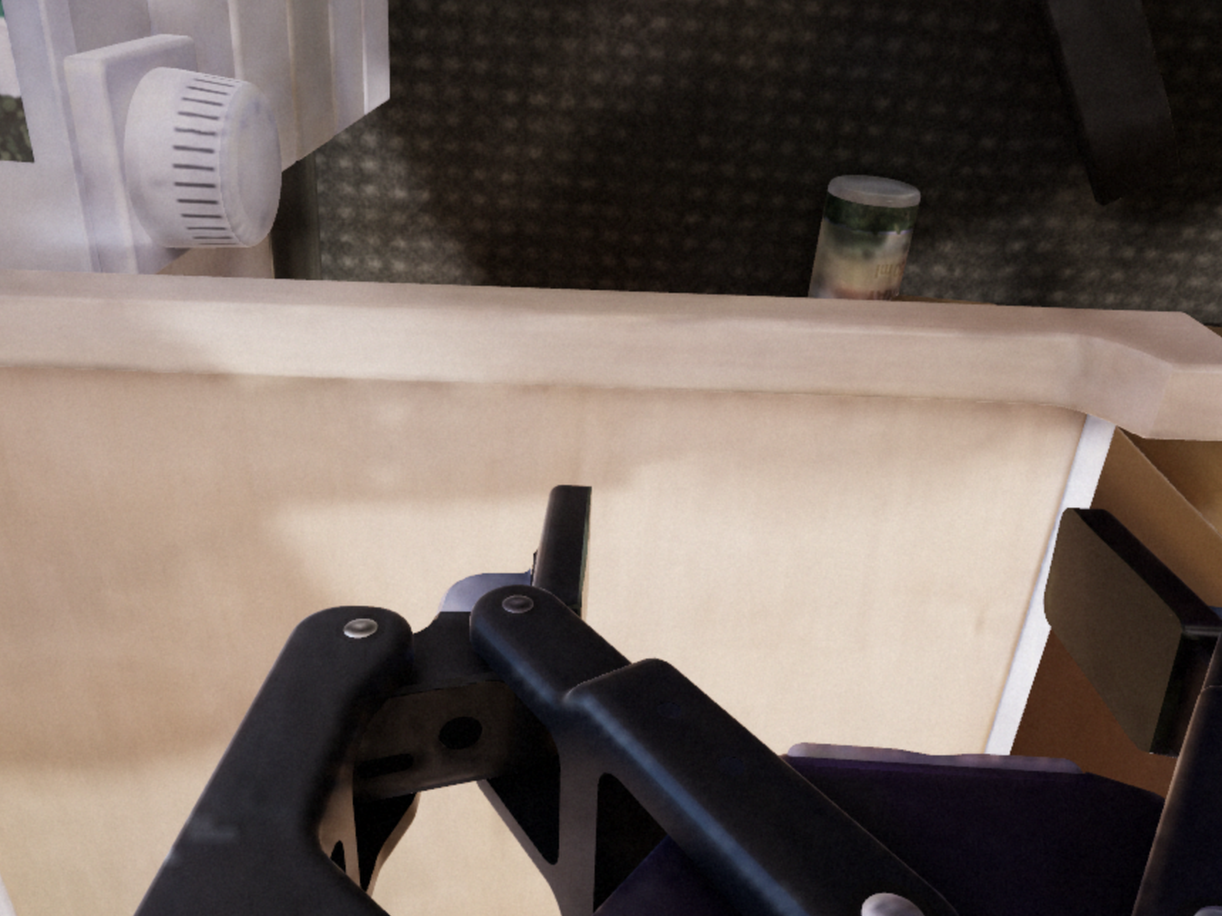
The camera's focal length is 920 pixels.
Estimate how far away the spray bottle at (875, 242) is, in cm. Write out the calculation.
Real size ≈ 8.4 cm
Endpoints: (819, 232), (908, 249)
Size in pixels = √((908 - 819)² + (249 - 232)²) = 91 px
Distance from the camera = focal length · real size / size in pixels = 920 · 8.4 / 91 = 84.9 cm
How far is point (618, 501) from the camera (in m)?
0.25
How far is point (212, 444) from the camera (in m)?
0.24
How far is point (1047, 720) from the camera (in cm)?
51.3
